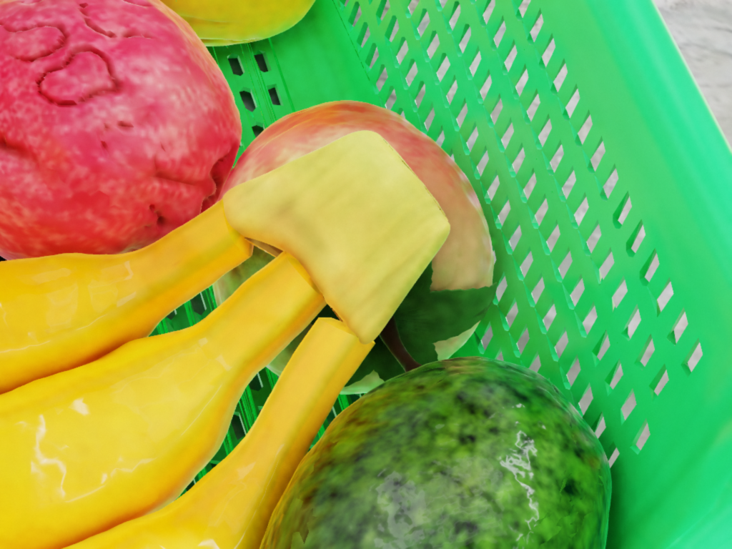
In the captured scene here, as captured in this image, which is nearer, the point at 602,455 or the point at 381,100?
the point at 602,455

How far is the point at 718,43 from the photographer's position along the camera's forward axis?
60.3cm

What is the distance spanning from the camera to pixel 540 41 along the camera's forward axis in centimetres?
47.6

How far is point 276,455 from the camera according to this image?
0.449 metres

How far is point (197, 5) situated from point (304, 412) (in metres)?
0.131

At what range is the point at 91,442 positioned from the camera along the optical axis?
0.446 meters

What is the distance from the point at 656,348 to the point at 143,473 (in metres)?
0.102

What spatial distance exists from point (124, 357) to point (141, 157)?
0.042 meters

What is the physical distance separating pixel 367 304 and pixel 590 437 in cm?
5.0

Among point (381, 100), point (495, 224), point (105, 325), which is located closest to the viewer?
point (105, 325)

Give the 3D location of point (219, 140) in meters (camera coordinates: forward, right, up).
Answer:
(0.492, -0.031, 0.028)

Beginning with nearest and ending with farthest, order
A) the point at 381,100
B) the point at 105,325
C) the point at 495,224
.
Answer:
1. the point at 105,325
2. the point at 495,224
3. the point at 381,100

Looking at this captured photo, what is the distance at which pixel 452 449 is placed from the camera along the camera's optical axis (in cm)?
42.4

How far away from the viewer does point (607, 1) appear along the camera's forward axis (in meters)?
0.455

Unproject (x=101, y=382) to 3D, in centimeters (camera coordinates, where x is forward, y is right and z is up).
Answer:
(45.3, -5.2, -2.1)

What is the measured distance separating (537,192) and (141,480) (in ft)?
0.332

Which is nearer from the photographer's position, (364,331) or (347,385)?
(364,331)

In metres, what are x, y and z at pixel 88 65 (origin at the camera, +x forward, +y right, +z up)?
(0.470, -0.056, 0.042)

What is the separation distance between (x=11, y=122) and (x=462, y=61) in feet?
0.335

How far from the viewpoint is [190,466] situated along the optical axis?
18.07 inches

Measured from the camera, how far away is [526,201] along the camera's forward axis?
48.5 cm

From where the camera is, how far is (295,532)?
42.8 cm

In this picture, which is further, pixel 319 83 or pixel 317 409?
pixel 319 83
